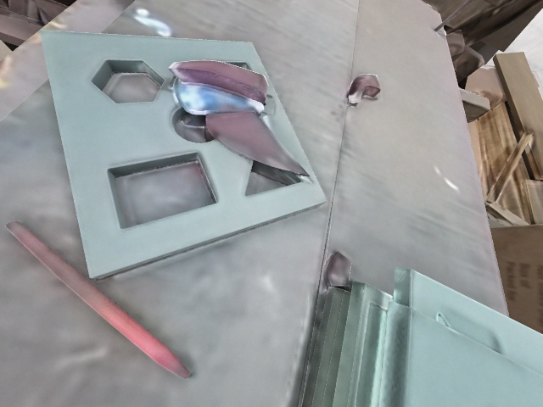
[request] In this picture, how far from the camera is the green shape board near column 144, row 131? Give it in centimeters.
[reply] 9.3 centimetres
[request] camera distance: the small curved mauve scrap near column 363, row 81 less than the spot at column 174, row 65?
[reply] no
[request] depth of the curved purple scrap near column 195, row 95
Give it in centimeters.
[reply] 10.3 centimetres
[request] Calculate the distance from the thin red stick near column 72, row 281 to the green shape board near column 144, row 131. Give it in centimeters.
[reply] 7.4 centimetres
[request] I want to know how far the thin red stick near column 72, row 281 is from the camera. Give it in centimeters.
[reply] 7.1 centimetres
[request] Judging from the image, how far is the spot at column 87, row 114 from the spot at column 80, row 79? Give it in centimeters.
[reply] 2.2 centimetres
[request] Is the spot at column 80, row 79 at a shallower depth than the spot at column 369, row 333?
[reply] no
